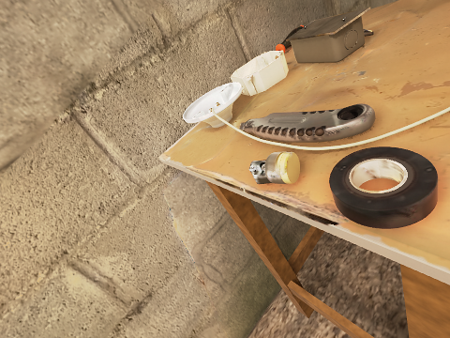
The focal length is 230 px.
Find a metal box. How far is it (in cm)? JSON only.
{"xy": [315, 47], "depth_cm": 36.3}
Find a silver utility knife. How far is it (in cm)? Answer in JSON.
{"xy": [353, 116], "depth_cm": 22.3}
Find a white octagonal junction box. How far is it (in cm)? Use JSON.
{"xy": [253, 82], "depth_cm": 39.7}
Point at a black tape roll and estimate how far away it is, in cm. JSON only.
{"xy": [423, 176], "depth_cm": 13.7}
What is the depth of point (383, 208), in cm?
13.4
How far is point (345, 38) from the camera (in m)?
0.330
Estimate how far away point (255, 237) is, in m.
0.498
